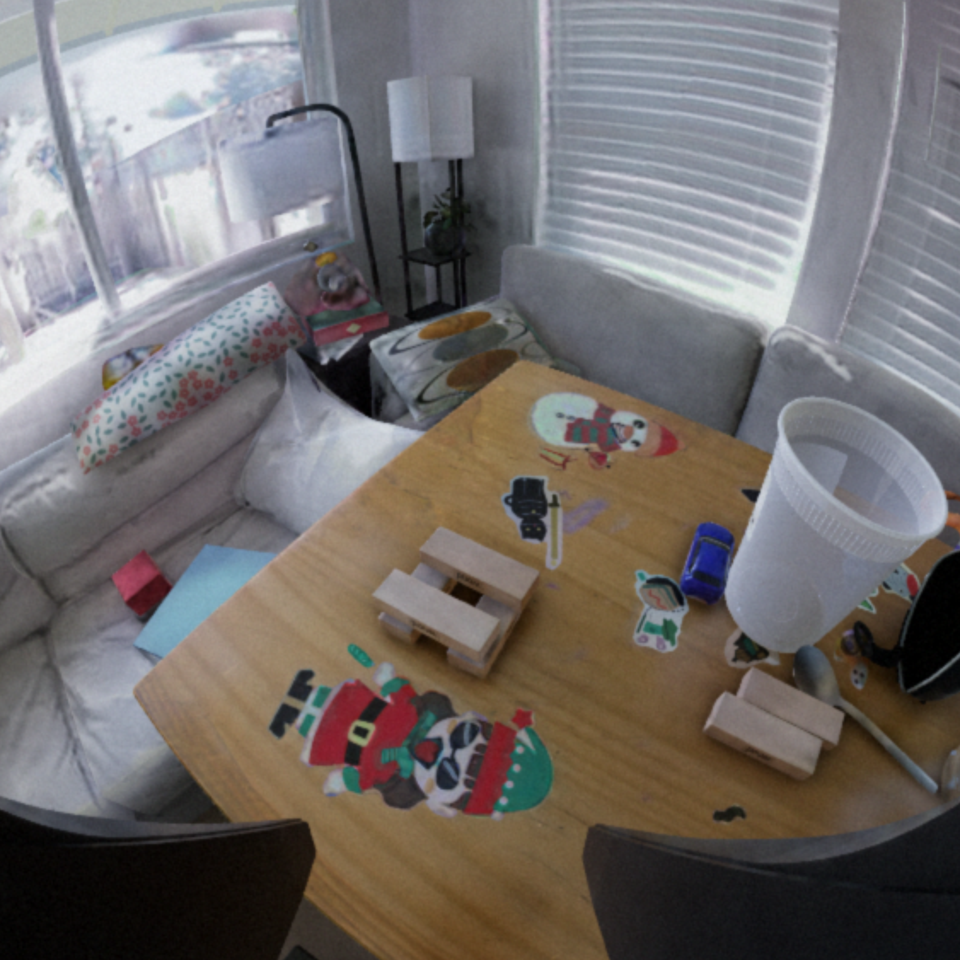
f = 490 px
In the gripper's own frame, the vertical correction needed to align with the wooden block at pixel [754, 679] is 65 millimetres down.
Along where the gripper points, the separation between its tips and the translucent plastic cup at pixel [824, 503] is 118 millimetres.
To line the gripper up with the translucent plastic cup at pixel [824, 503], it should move 174 millimetres to the right and 50 millimetres up.
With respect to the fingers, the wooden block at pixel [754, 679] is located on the right.
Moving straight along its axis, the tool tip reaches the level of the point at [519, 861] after 94 millimetres.
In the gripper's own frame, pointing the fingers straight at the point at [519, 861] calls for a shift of 30 millimetres to the right and 131 millimetres down.
